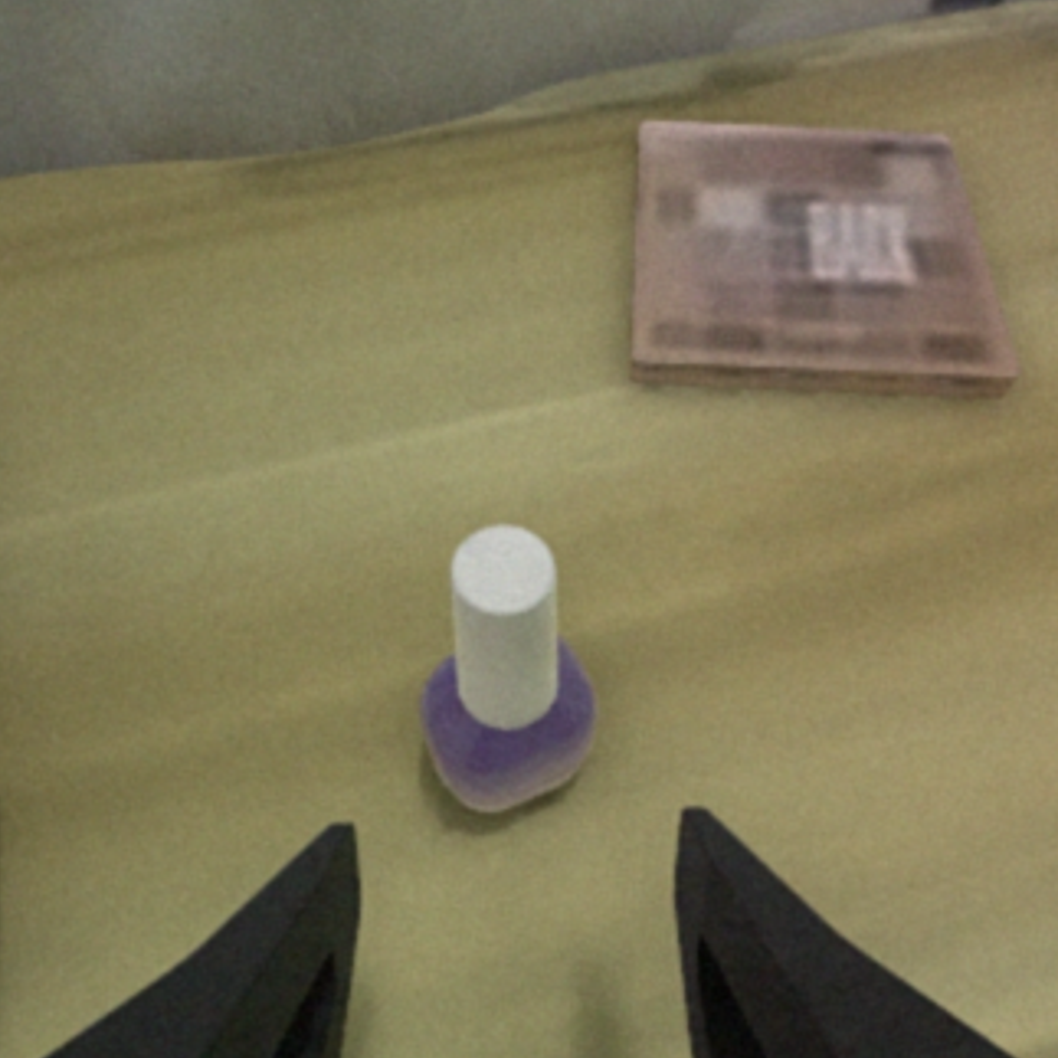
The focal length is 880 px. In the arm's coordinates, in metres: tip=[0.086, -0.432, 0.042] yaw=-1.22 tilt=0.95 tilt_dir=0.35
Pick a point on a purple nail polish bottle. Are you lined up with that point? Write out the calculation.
Purple nail polish bottle: at (535, 758)
Going straight down, the gripper lands at: (519, 925)
Offset right in the image ≈ 0.003 m
Offset up in the image ≈ 0.023 m
Image right, in the arm's axes = (cos(yaw), sin(yaw)) = (cos(-1.22), sin(-1.22)) = (0.344, -0.939)
Image up, in the arm's axes = (-sin(yaw), cos(yaw)) = (0.939, 0.344)
Move = offset right * image right + offset up * image up = 0.003 * (0.344, -0.939) + 0.023 * (0.939, 0.344) = (0.023, 0.005) m
Target = tip + move = (0.086, -0.432) + (0.023, 0.005) = (0.109, -0.427) m
Length of the move = sqrt(0.023^2 + 0.005^2) = 0.024 m
Lined up (within 0.02 m)? 0.024 >= 0.02, so no
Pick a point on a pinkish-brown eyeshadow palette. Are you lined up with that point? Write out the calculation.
Pinkish-brown eyeshadow palette: at (899, 266)
Going straight down, the gripper lands at: (519, 925)
Offset right in the image ≈ 0.104 m
Offset up in the image ≈ 0.170 m
Image right, in the arm's axes = (cos(yaw), sin(yaw)) = (cos(-1.22), sin(-1.22)) = (0.344, -0.939)
Image up, in the arm's axes = (-sin(yaw), cos(yaw)) = (0.939, 0.344)
Move = offset right * image right + offset up * image up = 0.104 * (0.344, -0.939) + 0.170 * (0.939, 0.344) = (0.195, -0.039) m
Target = tip + move = (0.086, -0.432) + (0.195, -0.039) = (0.281, -0.471) m
Length of the move = sqrt(0.195^2 + (-0.039)^2) = 0.199 m
Lined up (within 0.02 m)? 0.199 >= 0.02, so no
